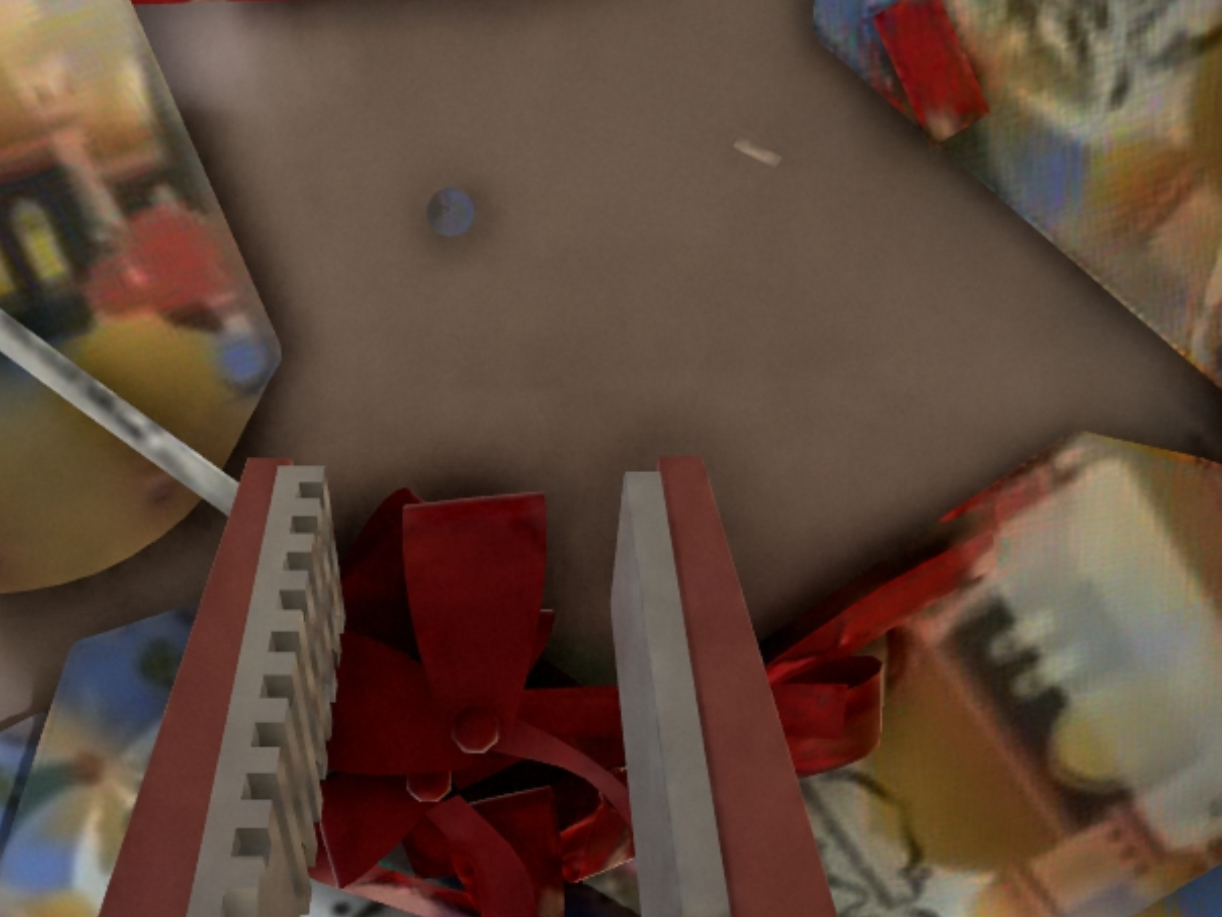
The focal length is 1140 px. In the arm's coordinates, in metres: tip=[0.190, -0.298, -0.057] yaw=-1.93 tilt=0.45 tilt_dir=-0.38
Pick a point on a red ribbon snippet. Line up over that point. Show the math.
Red ribbon snippet: at (903, 27)
Where the gripper would land: (476, 509)
Error right in the picture ~ 0.042 m
Error up in the picture ~ 0.046 m
Picture right, in the arm's axes = (cos(yaw), sin(yaw)) = (cos(-1.93), sin(-1.93)) = (-0.352, -0.936)
Picture up, in the arm's axes = (-sin(yaw), cos(yaw)) = (0.936, -0.352)
Move = error right * picture right + error up * picture up = 0.042 * (-0.352, -0.936) + 0.046 * (0.936, -0.352) = (0.028, -0.056) m
Target = tip + move = (0.190, -0.298) + (0.028, -0.056) = (0.218, -0.354) m
Length of the move = sqrt(0.028**2 + (-0.056)**2) = 0.063 m
Lined up before moving (within 0.02 m)? 0.063 >= 0.02, so no
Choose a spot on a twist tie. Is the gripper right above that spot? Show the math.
Twist tie: at (23, 351)
Where the gripper would land: (476, 509)
Error right in the picture ~ -0.047 m
Error up in the picture ~ 0.014 m
Picture right, in the arm's axes = (cos(yaw), sin(yaw)) = (cos(-1.93), sin(-1.93)) = (-0.352, -0.936)
Picture up, in the arm's axes = (-sin(yaw), cos(yaw)) = (0.936, -0.352)
Move = error right * picture right + error up * picture up = -0.047 * (-0.352, -0.936) + 0.014 * (0.936, -0.352) = (0.030, 0.039) m
Target = tip + move = (0.190, -0.298) + (0.030, 0.039) = (0.220, -0.259) m
Length of the move = sqrt(0.030**2 + 0.039**2) = 0.049 m
Lined up (within 0.02 m)? 0.049 >= 0.02, so no
